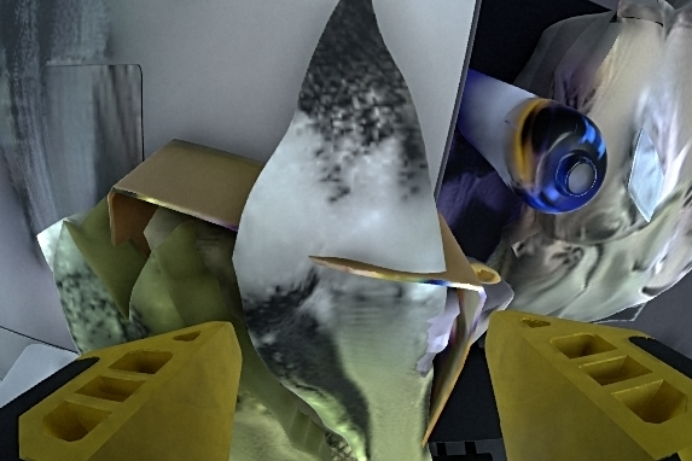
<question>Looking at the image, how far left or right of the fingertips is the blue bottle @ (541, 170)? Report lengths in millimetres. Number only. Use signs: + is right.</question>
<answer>108</answer>
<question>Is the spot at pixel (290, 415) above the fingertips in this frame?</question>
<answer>no</answer>
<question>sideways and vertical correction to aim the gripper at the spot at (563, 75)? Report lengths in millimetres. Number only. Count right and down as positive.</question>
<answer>(200, -37)</answer>
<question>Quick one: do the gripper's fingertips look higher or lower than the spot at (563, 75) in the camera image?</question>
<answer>lower</answer>
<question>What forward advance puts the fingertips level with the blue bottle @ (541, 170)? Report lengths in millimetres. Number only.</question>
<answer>134</answer>
